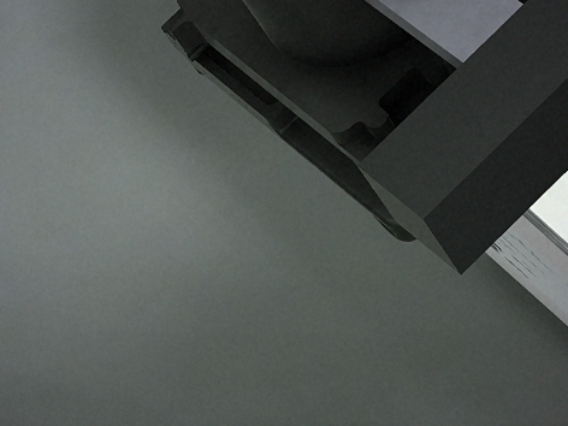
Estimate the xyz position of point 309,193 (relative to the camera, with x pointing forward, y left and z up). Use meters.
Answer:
(0.846, -0.008, 0.006)

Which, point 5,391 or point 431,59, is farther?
point 5,391

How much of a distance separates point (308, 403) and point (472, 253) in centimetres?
22.2

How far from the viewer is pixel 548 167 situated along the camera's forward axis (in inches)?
23.73

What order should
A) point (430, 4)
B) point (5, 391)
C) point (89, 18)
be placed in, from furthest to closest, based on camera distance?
point (89, 18)
point (5, 391)
point (430, 4)

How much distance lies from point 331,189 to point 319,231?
0.051 feet

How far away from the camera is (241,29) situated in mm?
684

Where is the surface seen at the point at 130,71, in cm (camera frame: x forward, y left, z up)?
(86.8, 5.2, 4.8)

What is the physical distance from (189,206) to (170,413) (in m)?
0.072

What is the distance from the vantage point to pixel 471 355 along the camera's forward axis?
82.0 cm

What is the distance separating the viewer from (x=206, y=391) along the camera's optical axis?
0.819 meters

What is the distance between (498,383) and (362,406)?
4.3cm

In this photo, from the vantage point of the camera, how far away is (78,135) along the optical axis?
2.820 ft

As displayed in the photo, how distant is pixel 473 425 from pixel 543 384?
2.6 centimetres

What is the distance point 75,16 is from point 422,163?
0.308 meters

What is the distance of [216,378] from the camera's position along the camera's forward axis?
2.693 feet

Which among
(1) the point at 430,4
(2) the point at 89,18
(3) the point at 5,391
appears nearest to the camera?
(1) the point at 430,4

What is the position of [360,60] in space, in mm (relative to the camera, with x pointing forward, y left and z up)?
(660, -19, 39)

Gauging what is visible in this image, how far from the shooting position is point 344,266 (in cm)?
83.5

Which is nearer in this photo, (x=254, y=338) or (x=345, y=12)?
(x=345, y=12)

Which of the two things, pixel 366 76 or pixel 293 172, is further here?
pixel 293 172

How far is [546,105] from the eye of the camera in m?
0.591

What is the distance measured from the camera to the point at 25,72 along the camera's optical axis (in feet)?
2.855
